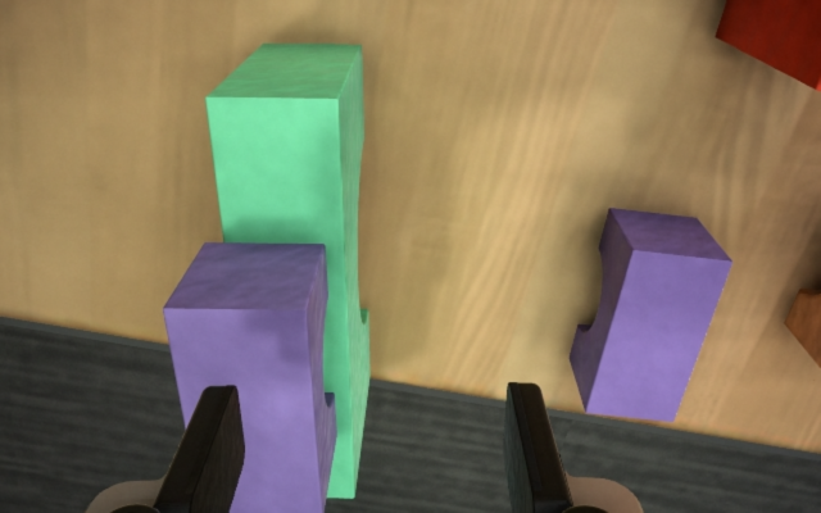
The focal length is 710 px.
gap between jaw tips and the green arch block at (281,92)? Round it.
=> Roughly 9 cm
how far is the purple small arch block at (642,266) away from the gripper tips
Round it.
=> Roughly 13 cm
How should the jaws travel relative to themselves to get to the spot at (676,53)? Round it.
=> Right by 10 cm, up by 6 cm and forward by 13 cm
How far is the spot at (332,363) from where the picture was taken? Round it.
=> Roughly 23 cm
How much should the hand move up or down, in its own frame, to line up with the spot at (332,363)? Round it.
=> Down by 3 cm
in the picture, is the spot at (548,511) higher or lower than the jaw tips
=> Lower
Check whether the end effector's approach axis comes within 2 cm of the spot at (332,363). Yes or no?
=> No
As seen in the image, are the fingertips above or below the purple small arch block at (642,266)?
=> Below
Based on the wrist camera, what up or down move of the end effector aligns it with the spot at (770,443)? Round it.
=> Down by 12 cm
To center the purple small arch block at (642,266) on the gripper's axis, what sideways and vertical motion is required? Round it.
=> Right by 9 cm and down by 1 cm
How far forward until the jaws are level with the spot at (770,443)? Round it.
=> Roughly 13 cm
